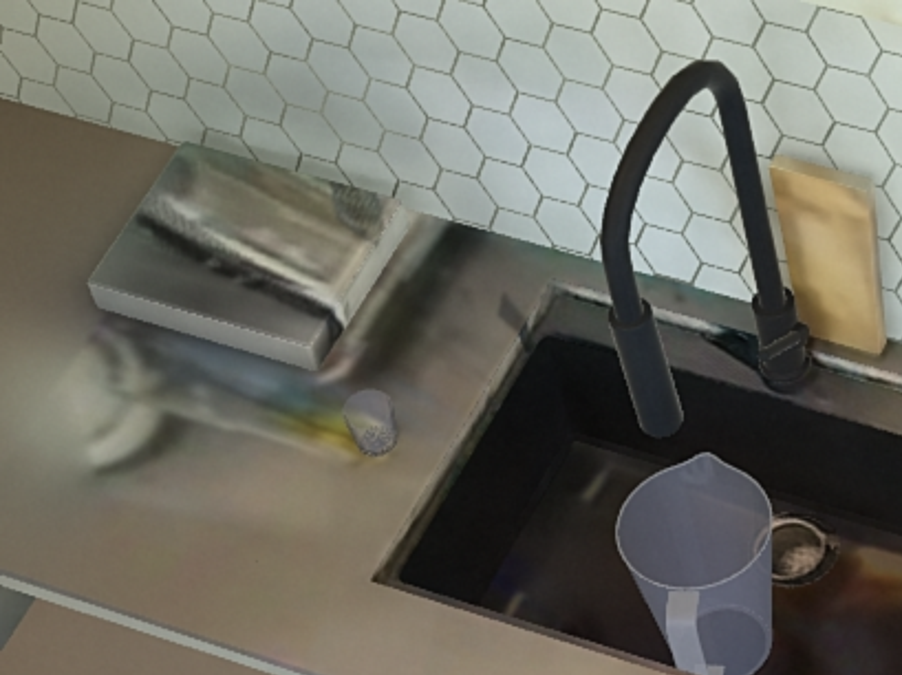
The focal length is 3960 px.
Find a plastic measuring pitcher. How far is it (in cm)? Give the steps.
Location: (717, 601)
Edge pixels: (666, 467), (763, 665)
Size in pixels = sqrt((763 - 666)^2 + (665 - 467)^2) = 220 px
Real size: about 24.3 cm
Depth = focal length * real size / size in pixels = 3960 * 24.3 / 220 = 437.4 cm
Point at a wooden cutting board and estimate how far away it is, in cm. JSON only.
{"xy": [830, 230], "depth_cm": 401.5}
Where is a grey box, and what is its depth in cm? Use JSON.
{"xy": [312, 241], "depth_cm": 430.2}
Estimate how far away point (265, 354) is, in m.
4.264
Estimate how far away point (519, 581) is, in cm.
429.6
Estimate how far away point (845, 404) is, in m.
4.149
